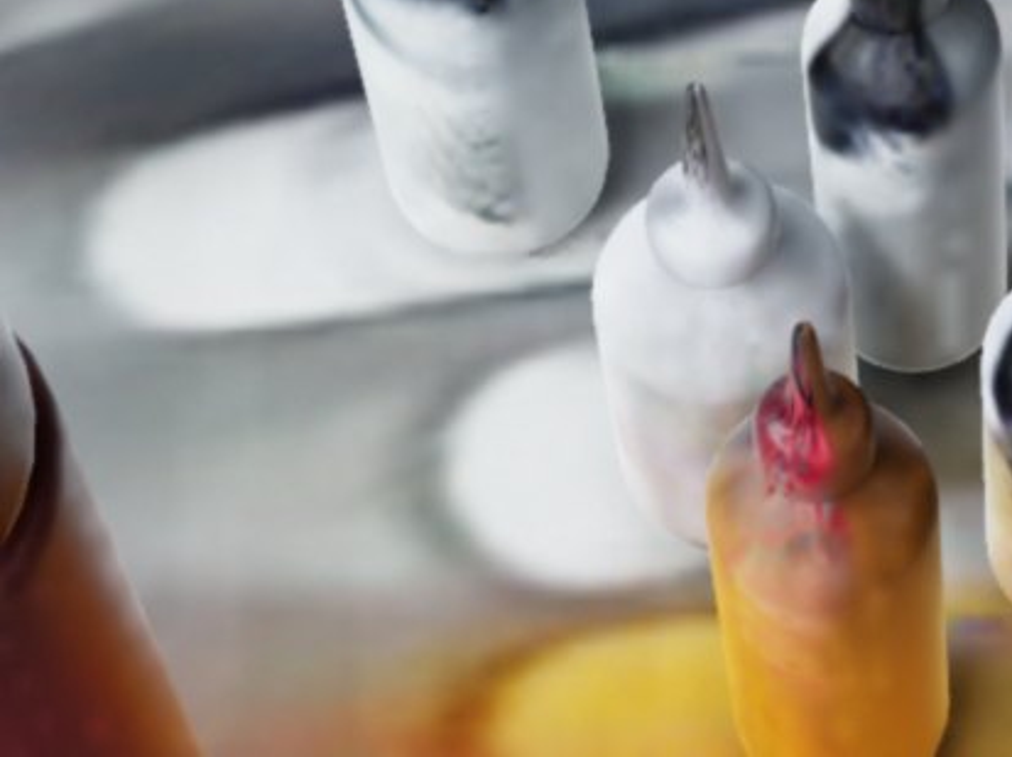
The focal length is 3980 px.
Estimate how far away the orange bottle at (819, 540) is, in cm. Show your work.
Actual size ~ 4.3 cm
Opposite edges: (708, 546), (940, 535)
Size in pixels = sqrt((940 - 708)**2 + (546 - 535)**2) = 232 px
Depth = focal length * actual size / size in pixels = 3980 * 4.3 / 232 = 73.8 cm
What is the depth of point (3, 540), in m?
0.601
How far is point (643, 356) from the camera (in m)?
0.781
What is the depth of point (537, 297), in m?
0.878
